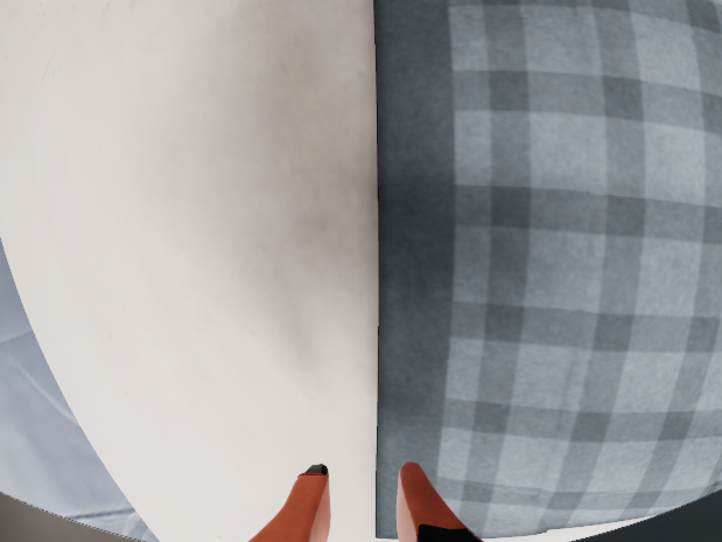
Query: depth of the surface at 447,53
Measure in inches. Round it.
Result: 5 in
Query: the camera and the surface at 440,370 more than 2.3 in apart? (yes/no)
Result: yes
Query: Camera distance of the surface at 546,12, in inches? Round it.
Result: 4 in
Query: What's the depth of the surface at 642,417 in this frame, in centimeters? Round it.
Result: 12 cm
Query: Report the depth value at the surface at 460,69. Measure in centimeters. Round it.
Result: 12 cm
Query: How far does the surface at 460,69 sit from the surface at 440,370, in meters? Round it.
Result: 0.11 m
